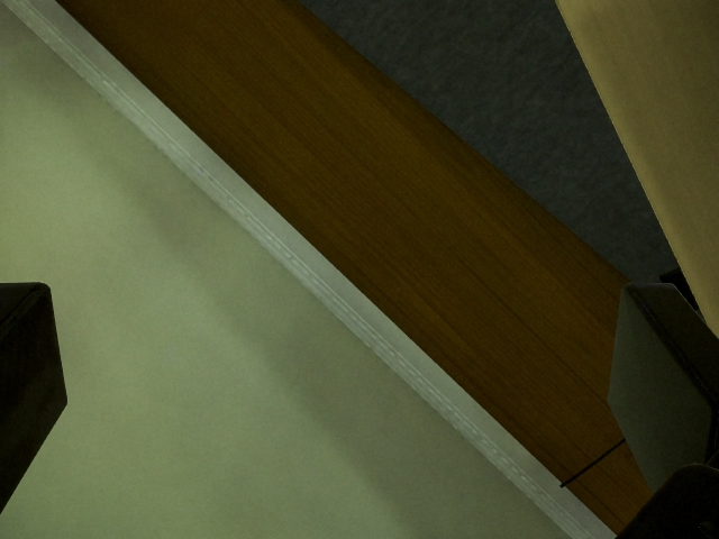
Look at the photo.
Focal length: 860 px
How far is the point at (x=325, y=35) from where the picture was taken (feet)? Round it.
=> 5
How far is the point at (x=98, y=28) from where the picture was taken (feet)? Round it.
=> 5
How far is the point at (x=79, y=15) from where the picture was taken (feet)? Round it.
=> 5
